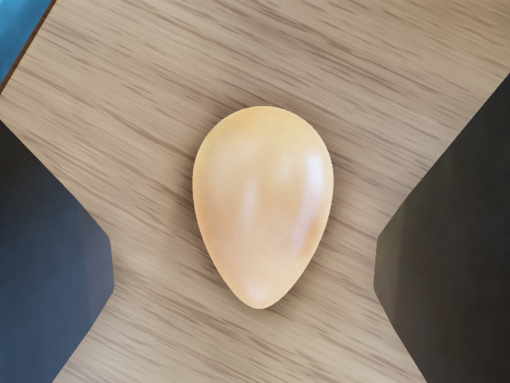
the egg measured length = 43 mm
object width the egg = 29 mm
